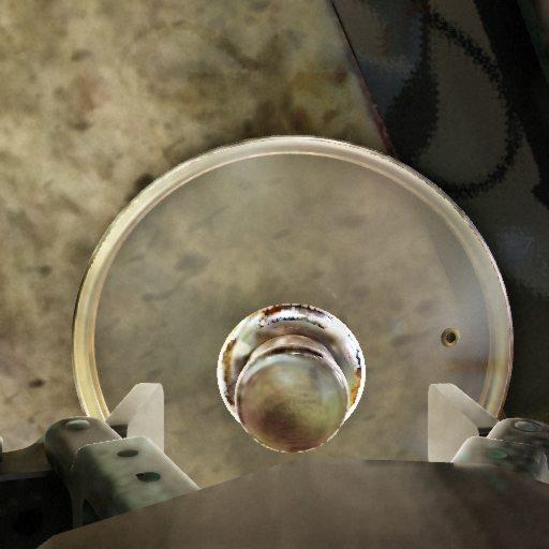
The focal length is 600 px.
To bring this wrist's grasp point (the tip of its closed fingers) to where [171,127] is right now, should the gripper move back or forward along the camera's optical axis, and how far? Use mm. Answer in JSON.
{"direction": "forward", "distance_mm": 88}

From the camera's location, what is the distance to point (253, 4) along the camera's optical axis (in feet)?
0.795

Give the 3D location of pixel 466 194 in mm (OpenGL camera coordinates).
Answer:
(82, 34, -256)

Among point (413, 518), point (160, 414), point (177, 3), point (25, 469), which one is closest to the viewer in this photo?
point (413, 518)

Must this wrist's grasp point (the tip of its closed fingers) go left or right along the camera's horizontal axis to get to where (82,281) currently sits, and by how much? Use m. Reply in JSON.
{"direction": "left", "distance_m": 0.088}

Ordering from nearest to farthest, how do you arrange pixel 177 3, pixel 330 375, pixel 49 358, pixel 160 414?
pixel 160 414, pixel 330 375, pixel 177 3, pixel 49 358

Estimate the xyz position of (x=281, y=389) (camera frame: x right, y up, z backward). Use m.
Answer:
(0.003, -0.042, -0.219)

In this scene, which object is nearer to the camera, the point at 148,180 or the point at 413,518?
the point at 413,518

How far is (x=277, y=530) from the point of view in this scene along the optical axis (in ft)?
0.088

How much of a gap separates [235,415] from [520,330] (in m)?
0.132

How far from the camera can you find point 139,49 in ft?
0.807

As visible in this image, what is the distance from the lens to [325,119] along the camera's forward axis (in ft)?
0.827

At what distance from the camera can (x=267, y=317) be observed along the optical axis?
0.240m

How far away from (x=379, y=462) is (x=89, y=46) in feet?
0.820

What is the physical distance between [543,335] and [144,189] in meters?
0.186

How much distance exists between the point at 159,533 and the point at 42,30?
0.258 metres

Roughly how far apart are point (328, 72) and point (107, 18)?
3.62 inches

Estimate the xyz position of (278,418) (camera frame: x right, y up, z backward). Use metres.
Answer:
(0.001, -0.053, -0.221)

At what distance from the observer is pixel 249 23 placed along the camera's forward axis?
244 millimetres

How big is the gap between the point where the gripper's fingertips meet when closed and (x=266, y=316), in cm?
7.9

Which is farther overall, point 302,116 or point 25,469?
point 302,116

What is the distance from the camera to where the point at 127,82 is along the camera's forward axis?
249mm

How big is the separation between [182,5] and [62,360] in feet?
0.533

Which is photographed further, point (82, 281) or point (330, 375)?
point (82, 281)

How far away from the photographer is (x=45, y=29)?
0.244 meters

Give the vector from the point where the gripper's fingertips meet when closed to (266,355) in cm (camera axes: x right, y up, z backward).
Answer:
(-0.9, 0.9, -5.5)

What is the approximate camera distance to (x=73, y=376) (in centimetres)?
27.7
